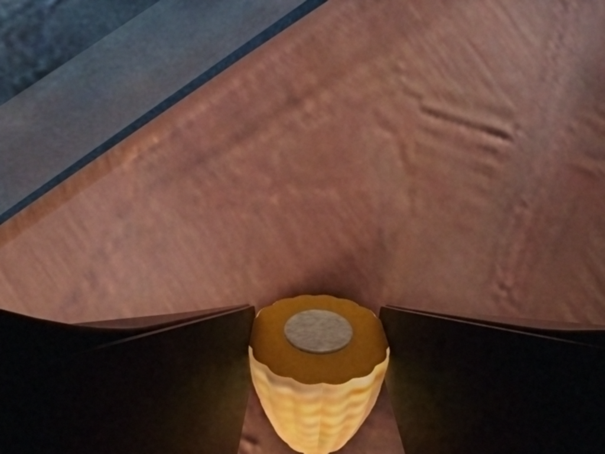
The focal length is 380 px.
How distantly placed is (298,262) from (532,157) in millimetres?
76

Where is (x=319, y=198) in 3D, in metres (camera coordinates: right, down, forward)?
(0.005, -0.008, 0.112)

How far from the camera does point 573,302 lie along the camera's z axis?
11.1 cm

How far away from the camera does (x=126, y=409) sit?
0.03 meters

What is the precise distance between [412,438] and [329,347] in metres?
0.02

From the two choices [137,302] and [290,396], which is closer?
[290,396]

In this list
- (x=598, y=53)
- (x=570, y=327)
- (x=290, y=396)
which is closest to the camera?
(x=570, y=327)

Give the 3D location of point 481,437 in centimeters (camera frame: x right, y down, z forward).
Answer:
(2.2, 2.5, 4.5)

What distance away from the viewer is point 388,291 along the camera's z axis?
11.2 cm

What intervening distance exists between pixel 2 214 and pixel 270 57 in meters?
0.19

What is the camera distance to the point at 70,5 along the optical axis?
14.3 centimetres

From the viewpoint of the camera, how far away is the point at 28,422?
0.066 feet

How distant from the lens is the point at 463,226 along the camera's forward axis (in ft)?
0.36

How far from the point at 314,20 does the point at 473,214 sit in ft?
0.24

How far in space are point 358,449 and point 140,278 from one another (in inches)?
3.25

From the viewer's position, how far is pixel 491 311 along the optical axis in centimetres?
11.1

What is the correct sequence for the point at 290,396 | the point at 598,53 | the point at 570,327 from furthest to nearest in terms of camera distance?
1. the point at 598,53
2. the point at 290,396
3. the point at 570,327

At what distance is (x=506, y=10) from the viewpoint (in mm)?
111

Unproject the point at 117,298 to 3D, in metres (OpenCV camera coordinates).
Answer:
(-0.055, 0.021, 0.112)

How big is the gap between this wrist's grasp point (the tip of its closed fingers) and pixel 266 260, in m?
0.02

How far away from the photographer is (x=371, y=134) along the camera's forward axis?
0.365 feet

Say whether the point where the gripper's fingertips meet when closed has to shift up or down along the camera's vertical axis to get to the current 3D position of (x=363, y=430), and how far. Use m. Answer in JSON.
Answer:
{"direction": "down", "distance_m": 0.036}

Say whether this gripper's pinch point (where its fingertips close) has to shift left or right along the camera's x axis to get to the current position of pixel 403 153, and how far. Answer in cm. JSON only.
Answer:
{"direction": "right", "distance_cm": 2.7}

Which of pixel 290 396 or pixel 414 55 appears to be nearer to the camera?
pixel 290 396

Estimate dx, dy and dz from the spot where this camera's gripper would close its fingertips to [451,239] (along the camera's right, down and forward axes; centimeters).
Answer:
(4.1, -2.0, 1.4)

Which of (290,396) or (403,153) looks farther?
(403,153)

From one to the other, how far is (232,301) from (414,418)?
0.200 feet
